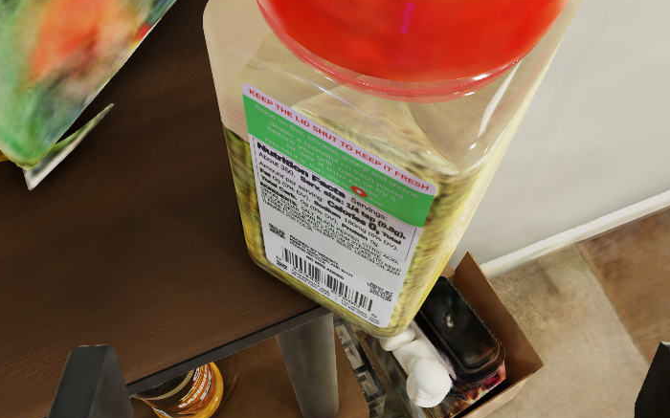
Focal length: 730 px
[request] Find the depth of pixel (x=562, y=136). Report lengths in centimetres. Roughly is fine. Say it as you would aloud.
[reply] one hundred twenty-three centimetres
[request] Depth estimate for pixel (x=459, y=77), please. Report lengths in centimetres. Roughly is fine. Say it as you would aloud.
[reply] eleven centimetres
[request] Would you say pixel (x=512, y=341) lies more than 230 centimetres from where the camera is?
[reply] nope
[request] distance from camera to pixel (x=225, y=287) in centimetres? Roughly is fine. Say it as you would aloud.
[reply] twenty-three centimetres
